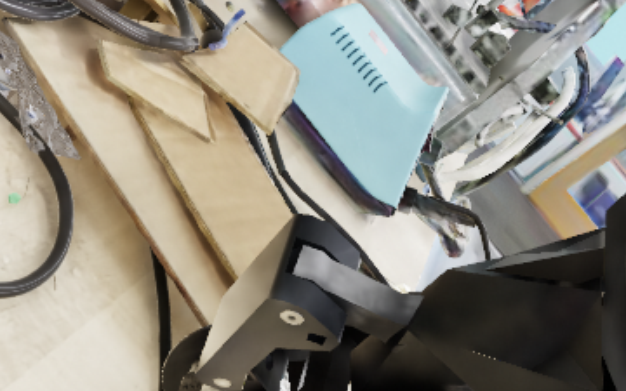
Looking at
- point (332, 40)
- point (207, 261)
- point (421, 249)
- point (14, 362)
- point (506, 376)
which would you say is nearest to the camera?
point (506, 376)

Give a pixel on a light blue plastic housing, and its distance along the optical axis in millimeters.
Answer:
(350,84), 642 millimeters

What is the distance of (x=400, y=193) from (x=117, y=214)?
0.931 ft

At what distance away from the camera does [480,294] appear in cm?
21.2

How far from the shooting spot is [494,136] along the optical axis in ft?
3.095

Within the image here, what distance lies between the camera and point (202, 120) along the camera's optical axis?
17.50 inches

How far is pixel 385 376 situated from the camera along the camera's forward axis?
235 millimetres

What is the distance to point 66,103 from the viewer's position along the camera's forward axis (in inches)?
15.40

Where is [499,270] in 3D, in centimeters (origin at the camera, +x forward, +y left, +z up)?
(21.8, -4.6, -1.8)

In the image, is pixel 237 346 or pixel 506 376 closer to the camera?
pixel 506 376

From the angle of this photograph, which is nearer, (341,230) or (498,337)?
(498,337)

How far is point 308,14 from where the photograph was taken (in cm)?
79.5

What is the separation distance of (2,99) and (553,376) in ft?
0.934

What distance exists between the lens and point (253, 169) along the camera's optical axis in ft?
1.501

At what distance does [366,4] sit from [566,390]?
63.4 cm

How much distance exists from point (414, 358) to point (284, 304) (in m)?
0.038

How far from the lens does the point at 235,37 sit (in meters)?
0.492

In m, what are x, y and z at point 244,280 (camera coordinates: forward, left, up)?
(0.248, 0.019, -0.023)
